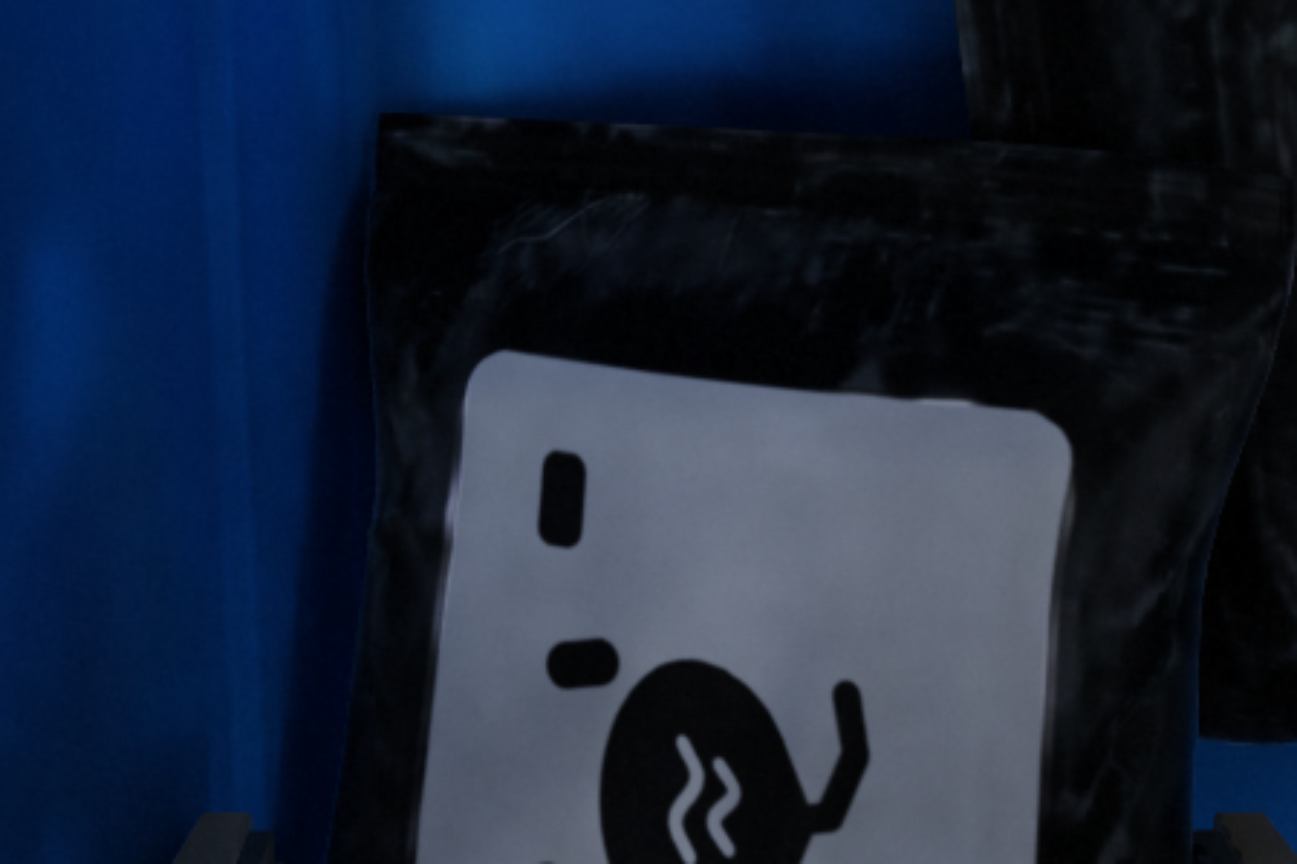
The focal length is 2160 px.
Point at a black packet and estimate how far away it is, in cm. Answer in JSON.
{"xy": [922, 778], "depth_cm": 16.6}
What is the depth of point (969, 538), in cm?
16.4
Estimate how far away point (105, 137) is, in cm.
17.1
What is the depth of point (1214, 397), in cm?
16.2
